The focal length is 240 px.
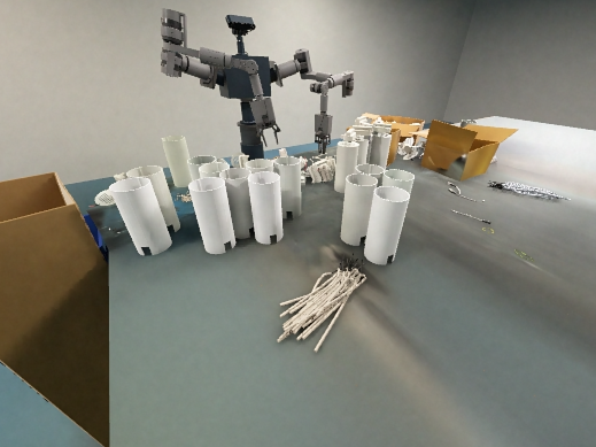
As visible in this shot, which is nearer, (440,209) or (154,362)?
(154,362)

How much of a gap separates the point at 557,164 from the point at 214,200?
1.84 metres

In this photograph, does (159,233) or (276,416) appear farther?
(159,233)

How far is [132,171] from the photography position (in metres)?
0.71

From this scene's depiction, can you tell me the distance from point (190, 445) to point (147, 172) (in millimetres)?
655

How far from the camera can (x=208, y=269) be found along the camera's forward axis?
2.124 ft

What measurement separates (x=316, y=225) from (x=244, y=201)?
25.0cm

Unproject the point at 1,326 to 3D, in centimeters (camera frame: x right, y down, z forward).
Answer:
(-69.6, 24.2, 64.7)

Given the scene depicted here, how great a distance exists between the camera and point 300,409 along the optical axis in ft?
1.27

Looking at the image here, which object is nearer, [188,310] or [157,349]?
[157,349]

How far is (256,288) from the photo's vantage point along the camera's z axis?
588mm

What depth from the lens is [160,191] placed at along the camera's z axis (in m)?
0.71

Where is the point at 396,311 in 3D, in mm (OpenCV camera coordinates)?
(218, 190, 520)

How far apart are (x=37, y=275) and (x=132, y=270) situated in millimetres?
214

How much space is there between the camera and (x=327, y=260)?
0.66 metres

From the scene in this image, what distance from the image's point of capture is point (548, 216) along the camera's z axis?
0.82 meters

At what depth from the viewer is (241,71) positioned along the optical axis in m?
1.38
